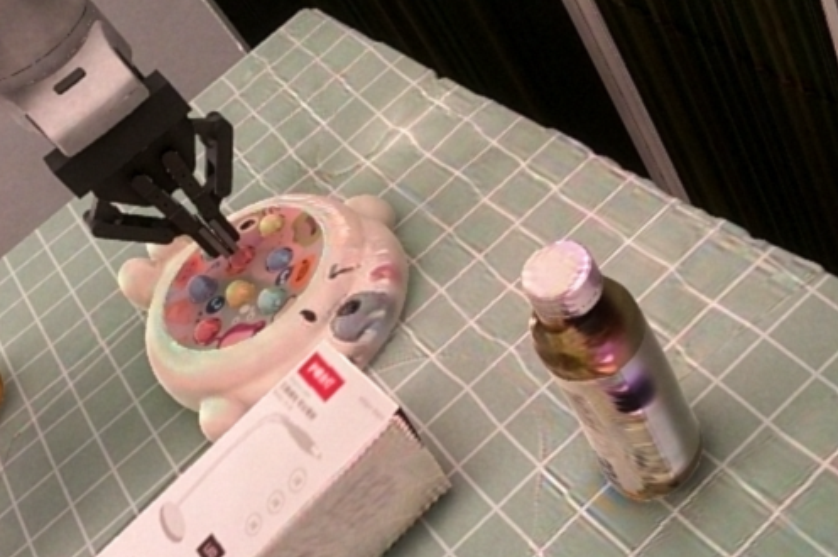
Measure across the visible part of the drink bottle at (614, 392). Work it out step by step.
Actual size ≈ 5.9 cm
Edges: (576, 414), (670, 362)
Size in the image = sqrt((670 - 576)^2 + (414 - 362)^2) = 107 px
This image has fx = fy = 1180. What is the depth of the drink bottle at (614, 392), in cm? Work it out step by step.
Depth = focal length * actual size / size in the image = 1180 * 5.9 / 107 = 65.1 cm
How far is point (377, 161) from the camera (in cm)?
102.1
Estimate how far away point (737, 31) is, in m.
1.02
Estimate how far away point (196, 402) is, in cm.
87.6
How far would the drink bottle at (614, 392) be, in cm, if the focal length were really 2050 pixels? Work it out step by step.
Depth = focal length * actual size / size in the image = 2050 * 5.9 / 107 = 113.0 cm
